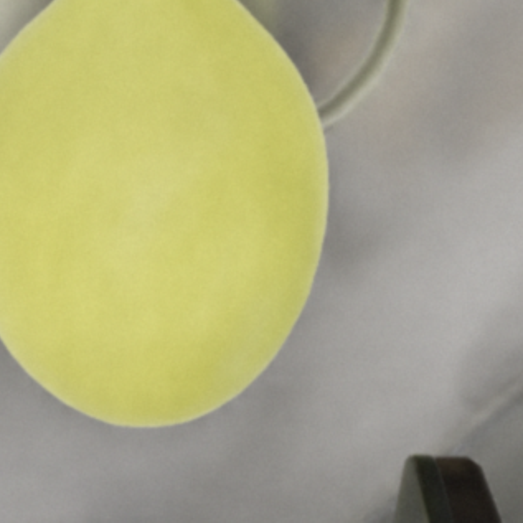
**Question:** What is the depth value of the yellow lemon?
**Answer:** 11.9 centimetres

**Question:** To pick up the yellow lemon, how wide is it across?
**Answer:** 4.1 centimetres

